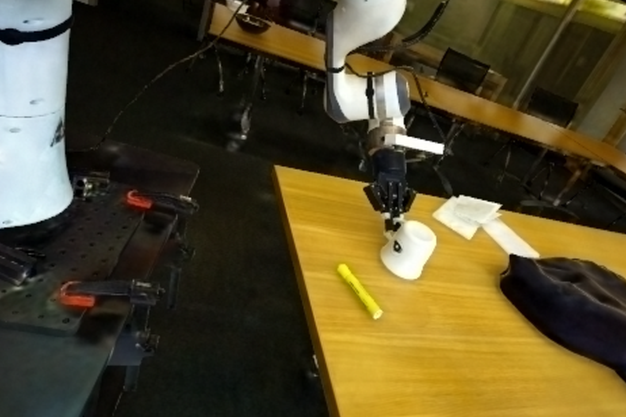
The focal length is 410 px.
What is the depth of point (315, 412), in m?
1.313
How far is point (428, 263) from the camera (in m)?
0.905
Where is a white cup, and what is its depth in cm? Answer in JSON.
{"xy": [401, 256], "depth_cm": 80.6}
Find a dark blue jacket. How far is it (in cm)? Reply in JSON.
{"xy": [556, 298], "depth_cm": 85.8}
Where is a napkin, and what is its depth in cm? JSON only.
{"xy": [464, 206], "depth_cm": 118.8}
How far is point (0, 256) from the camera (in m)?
0.471
